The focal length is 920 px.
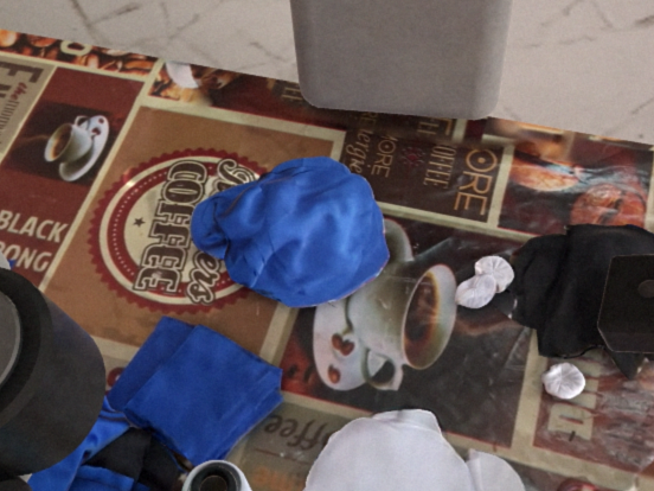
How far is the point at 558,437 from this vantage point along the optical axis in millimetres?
652

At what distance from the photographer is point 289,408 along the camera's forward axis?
674mm

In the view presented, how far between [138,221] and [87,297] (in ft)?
0.267

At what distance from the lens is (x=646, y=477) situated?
0.633 meters

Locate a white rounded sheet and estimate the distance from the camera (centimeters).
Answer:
[495,486], 63.3 centimeters

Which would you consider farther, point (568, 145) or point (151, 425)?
point (568, 145)

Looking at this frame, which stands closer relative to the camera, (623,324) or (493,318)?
(623,324)

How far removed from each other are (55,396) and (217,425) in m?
0.355

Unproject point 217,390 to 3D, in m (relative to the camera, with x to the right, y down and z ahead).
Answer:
(-0.081, 0.107, 0.673)

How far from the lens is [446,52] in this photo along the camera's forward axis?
70.6 cm

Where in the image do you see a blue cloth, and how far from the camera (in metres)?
(306,227), 0.744 metres

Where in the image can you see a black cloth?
(134, 458)

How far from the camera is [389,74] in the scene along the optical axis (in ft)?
2.410

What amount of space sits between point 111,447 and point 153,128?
31.9 centimetres

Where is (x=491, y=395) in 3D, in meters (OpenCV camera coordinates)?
(0.119, 0.108, 0.672)

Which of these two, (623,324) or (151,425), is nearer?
(623,324)

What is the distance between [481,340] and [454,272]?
6.3 centimetres

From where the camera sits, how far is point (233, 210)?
0.748 m

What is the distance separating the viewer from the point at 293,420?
2.192 ft

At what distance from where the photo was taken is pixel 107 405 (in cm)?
66.6

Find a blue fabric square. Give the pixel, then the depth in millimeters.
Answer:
(188, 410), 665 millimeters
